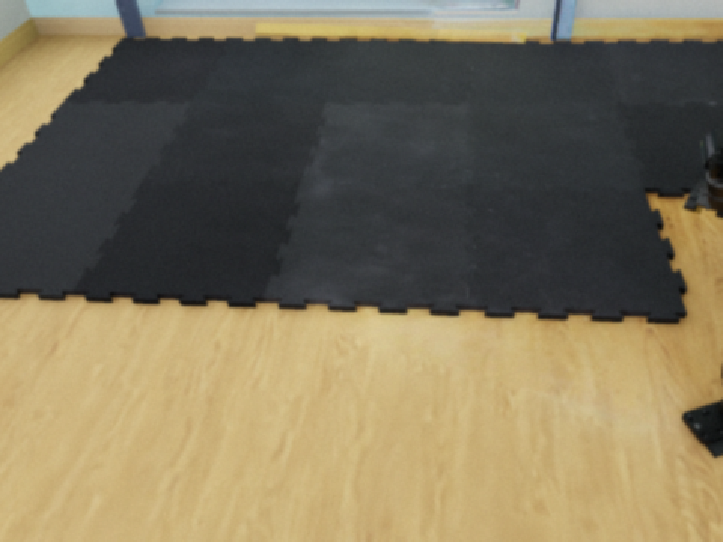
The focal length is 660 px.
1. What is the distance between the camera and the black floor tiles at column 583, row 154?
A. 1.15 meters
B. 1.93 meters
B. 1.93 meters
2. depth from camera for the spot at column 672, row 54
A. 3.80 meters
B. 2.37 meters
B. 2.37 meters
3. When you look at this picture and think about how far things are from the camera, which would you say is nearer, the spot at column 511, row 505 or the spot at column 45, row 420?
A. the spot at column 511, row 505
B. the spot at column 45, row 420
A. the spot at column 511, row 505
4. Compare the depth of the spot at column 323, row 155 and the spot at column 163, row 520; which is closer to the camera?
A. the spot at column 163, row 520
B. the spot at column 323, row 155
A. the spot at column 163, row 520
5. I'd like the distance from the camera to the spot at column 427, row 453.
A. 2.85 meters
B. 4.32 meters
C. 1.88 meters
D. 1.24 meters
D. 1.24 meters
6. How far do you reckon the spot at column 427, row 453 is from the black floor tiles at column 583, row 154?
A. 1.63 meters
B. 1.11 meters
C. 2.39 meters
B. 1.11 meters
